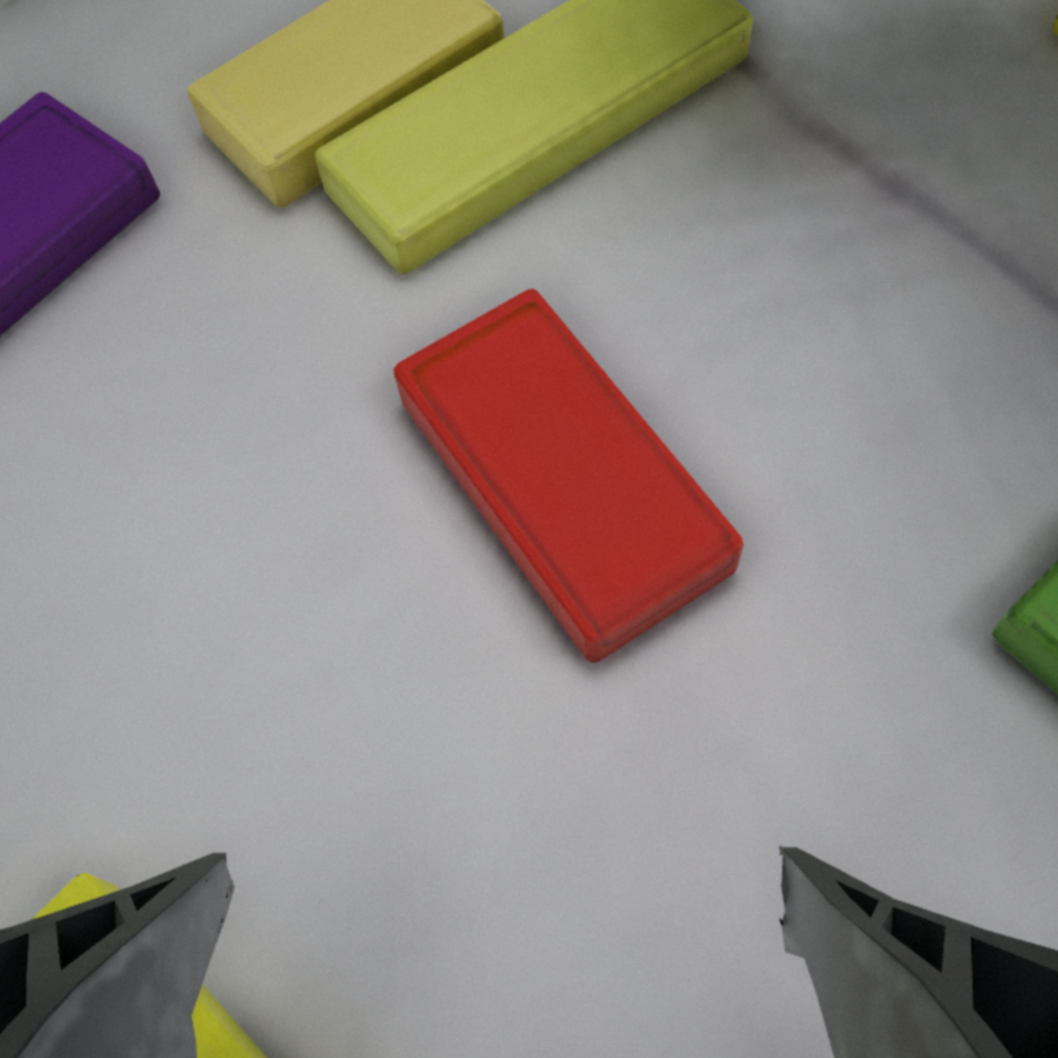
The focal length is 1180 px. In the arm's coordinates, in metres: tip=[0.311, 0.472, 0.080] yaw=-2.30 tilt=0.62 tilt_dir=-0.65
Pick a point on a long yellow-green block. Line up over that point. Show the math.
Long yellow-green block: at (407, 170)
Where the gripper would land: (534, 976)
Gap right in the picture ≈ -0.022 m
Gap up in the picture ≈ 0.144 m
Picture right, in the arm's axes = (cos(yaw), sin(yaw)) = (cos(-2.30), sin(-2.30)) = (-0.666, -0.746)
Picture up, in the arm's axes = (-sin(yaw), cos(yaw)) = (0.746, -0.666)
Move = gap right × picture right + gap up × picture up = -0.022 × (-0.666, -0.746) + 0.144 × (0.746, -0.666) = (0.122, -0.079) m
Goal = tip + move = (0.311, 0.472) + (0.122, -0.079) = (0.433, 0.393) m
Length of the move = √(0.122² + (-0.079)²) = 0.145 m
Lined up before moving (within 0.02 m)? 0.145 ≥ 0.02, so no
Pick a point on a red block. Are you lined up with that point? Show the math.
Red block: at (650, 544)
Where the gripper would land: (534, 976)
Gap right in the picture ≈ 0.020 m
Gap up in the picture ≈ 0.063 m
Picture right, in the arm's axes = (cos(yaw), sin(yaw)) = (cos(-2.30), sin(-2.30)) = (-0.666, -0.746)
Picture up, in the arm's axes = (-sin(yaw), cos(yaw)) = (0.746, -0.666)
Move = gap right × picture right + gap up × picture up = 0.020 × (-0.666, -0.746) + 0.063 × (0.746, -0.666) = (0.034, -0.057) m
Goal = tip + move = (0.311, 0.472) + (0.034, -0.057) = (0.345, 0.415) m
Length of the move = √(0.034² + (-0.057)²) = 0.066 m
Lined up (within 0.02 m)? 0.066 ≥ 0.02, so no
